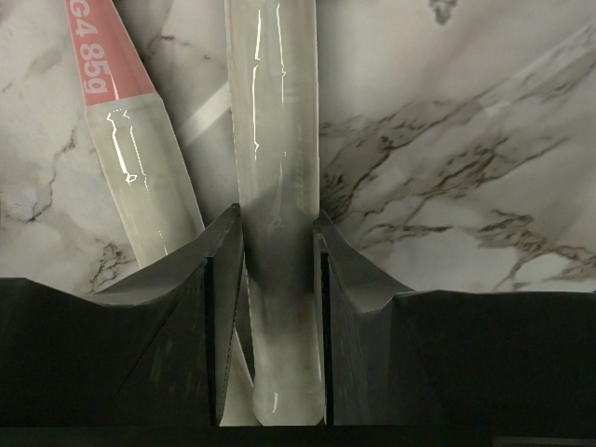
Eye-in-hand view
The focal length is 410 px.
The distance between the camera and the spot at pixel column 133, row 88 comes out to 128 millimetres.
Of the spot at pixel column 244, row 419 and the badminton racket seen at column 110, row 63, the one sitting further away is the spot at pixel column 244, row 419.
The real-world distance between the spot at pixel column 228, row 276 and the badminton racket seen at column 110, row 63 is approximately 74 millimetres.
The spot at pixel column 592, row 258 sits 141 millimetres from the camera.
Between the spot at pixel column 452, row 357 and the spot at pixel column 418, row 53, the one lying at greater depth is the spot at pixel column 418, row 53.
Taking depth into account, the spot at pixel column 418, row 53 and the spot at pixel column 592, row 258 are 92 millimetres apart.
